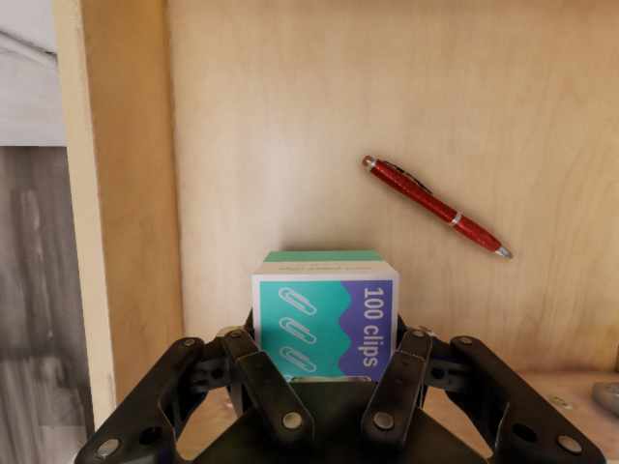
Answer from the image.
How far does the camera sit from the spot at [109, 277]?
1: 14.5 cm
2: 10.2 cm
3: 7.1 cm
1
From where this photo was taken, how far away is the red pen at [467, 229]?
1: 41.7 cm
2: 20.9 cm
2
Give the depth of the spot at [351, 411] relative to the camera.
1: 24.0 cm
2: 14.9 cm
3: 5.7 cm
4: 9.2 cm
4
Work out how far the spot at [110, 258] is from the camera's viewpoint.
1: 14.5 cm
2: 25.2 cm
1
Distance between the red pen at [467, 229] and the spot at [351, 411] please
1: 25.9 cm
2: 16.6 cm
2
